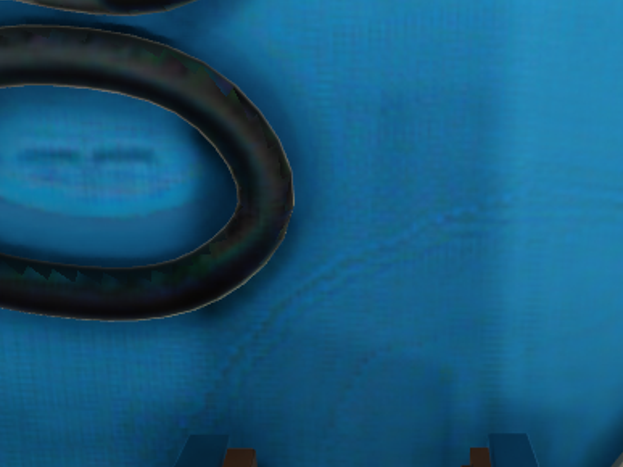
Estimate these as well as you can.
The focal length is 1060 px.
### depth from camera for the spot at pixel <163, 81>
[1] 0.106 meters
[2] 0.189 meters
1

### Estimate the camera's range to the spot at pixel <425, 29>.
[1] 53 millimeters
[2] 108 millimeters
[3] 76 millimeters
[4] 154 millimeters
2

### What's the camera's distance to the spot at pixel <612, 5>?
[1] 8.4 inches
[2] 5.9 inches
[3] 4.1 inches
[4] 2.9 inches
3

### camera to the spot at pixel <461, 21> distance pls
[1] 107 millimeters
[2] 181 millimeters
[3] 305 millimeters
1

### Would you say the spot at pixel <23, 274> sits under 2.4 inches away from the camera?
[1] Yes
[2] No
2

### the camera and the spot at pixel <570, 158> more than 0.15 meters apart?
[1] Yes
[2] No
2

